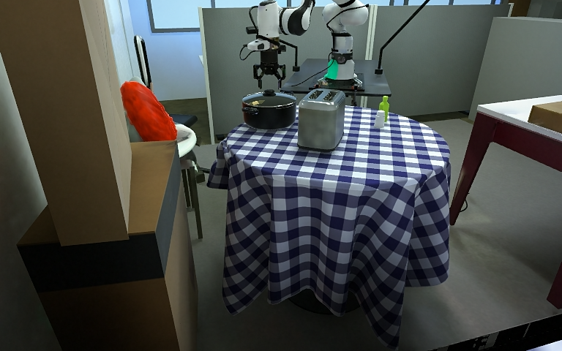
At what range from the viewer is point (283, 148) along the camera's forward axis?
4.443ft

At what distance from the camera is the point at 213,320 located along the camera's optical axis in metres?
1.62

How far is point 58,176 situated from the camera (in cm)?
75.5

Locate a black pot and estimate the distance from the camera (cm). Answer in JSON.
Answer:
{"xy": [264, 117], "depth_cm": 148.8}

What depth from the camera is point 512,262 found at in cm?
196.1

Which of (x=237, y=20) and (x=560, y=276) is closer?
(x=560, y=276)

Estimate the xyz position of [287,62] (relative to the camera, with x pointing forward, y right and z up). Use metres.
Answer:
(3.324, 0.058, 1.063)

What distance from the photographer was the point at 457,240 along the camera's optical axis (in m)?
2.14

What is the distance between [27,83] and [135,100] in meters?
1.14

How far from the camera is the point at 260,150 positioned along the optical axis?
4.403 feet

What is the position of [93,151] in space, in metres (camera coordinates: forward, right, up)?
(0.745, -0.396, 0.050)

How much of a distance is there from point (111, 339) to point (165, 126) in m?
1.12

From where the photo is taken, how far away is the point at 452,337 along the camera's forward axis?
1534 millimetres

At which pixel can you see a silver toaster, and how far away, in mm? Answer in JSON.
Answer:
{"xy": [320, 123], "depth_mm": 1264}

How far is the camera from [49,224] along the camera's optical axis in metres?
0.87

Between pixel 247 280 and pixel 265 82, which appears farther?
pixel 265 82

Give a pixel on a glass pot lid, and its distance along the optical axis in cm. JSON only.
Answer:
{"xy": [260, 98], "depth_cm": 152.4}

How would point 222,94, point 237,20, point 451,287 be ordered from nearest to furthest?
point 451,287 < point 237,20 < point 222,94

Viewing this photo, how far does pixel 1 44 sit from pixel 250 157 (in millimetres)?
776

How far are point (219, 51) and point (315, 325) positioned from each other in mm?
2443
